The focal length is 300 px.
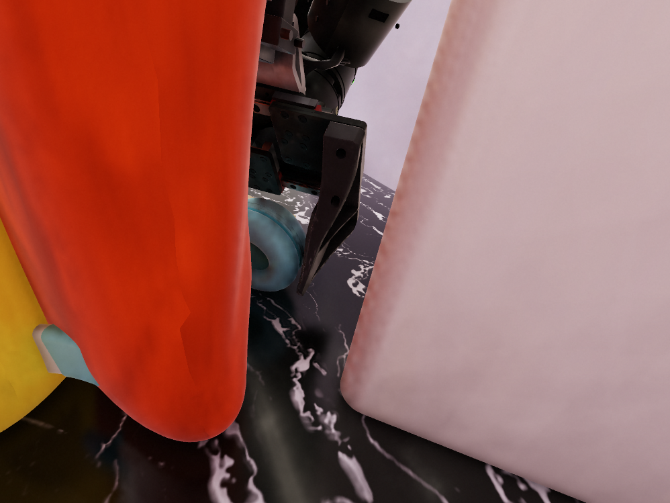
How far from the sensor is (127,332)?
0.101 metres

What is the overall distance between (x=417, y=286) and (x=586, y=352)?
2.81 inches

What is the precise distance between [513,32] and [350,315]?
8.19 inches

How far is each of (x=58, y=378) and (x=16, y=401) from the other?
0.067ft

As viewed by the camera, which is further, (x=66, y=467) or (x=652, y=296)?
(x=66, y=467)

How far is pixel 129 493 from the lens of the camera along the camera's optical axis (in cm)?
12.9

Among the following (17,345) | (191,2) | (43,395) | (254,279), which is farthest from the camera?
(254,279)

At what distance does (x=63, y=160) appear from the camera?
76 mm

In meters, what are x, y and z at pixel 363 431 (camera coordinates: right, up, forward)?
(0.016, -0.103, 0.171)

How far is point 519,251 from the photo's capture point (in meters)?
0.111

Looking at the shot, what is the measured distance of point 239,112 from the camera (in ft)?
0.304

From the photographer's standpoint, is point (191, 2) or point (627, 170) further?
point (627, 170)

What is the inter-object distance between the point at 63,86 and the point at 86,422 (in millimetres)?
162

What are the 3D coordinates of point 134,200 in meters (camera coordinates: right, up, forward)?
(-0.054, 0.014, 0.080)

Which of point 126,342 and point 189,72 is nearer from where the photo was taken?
point 189,72

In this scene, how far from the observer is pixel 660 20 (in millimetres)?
75

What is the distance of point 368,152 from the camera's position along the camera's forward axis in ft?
2.434

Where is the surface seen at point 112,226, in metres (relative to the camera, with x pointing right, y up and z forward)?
(-0.063, 0.007, 0.083)

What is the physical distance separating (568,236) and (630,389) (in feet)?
0.250

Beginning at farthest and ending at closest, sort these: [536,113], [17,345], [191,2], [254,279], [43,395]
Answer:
[254,279]
[43,395]
[17,345]
[536,113]
[191,2]

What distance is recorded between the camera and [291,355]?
0.206m

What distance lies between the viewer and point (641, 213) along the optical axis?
0.311ft

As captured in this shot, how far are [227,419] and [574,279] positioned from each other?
15.5cm
